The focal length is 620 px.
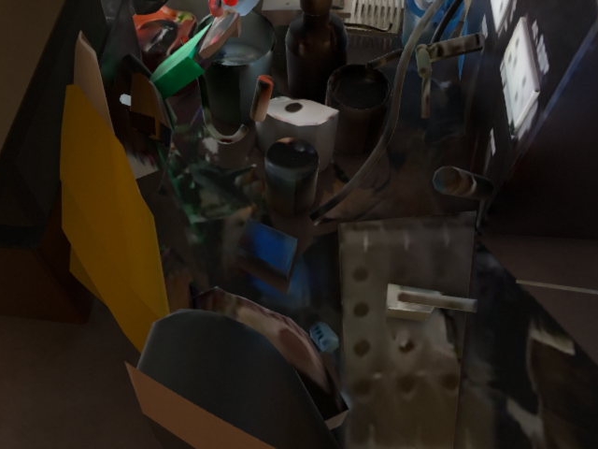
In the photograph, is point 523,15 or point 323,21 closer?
point 523,15

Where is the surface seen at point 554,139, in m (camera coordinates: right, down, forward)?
(0.193, -0.064, 0.478)

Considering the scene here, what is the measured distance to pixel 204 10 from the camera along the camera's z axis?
0.661m

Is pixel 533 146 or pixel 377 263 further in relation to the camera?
pixel 377 263

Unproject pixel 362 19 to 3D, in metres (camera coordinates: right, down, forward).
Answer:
(0.069, -0.224, 0.683)

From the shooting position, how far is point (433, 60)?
622 millimetres

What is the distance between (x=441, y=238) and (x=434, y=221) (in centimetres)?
1.9

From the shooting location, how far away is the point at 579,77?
0.421 meters

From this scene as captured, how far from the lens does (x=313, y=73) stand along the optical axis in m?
0.635

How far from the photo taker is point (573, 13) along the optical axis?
1.384ft

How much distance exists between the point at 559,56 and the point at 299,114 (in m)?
0.227

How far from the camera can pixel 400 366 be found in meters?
0.535

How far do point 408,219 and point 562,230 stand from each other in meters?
0.143

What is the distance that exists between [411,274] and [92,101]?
31.2cm

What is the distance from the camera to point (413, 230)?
590 mm

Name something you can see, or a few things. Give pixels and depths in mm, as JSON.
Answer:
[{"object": "blue flat box", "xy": [257, 248], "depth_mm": 569}, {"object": "dark cylinder", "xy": [282, 166], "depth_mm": 565}, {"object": "rectangular perforated plate", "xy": [397, 281], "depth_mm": 568}, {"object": "dark round tin", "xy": [358, 85], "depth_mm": 619}]

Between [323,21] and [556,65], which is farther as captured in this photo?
[323,21]

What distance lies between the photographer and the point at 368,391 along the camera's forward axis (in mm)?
526
